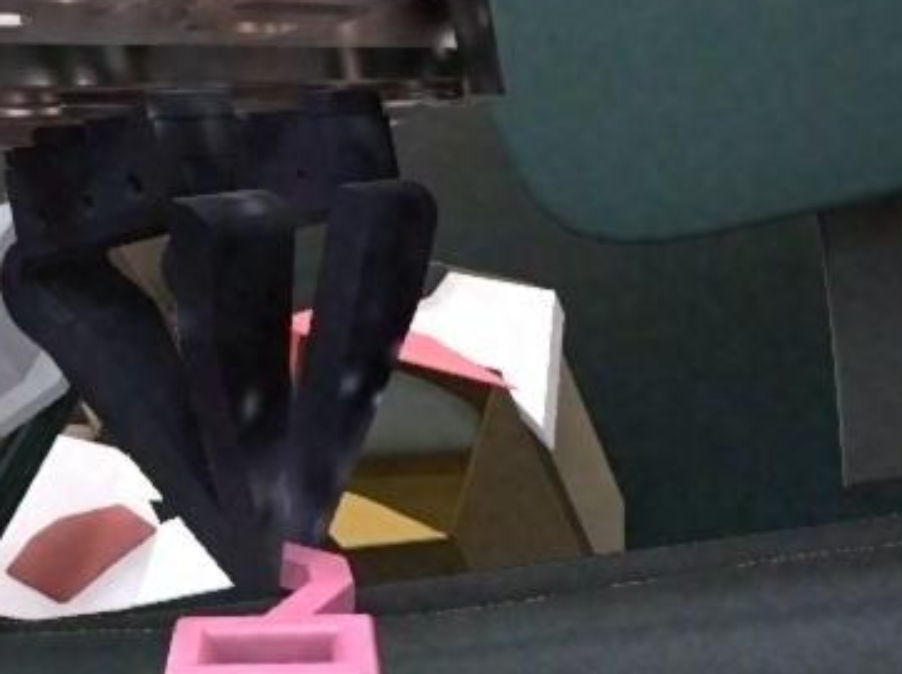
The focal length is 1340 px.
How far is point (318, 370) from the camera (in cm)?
23.8
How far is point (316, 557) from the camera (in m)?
0.24
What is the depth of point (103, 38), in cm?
25.8
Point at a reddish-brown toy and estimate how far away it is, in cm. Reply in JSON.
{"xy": [61, 552], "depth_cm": 103.6}
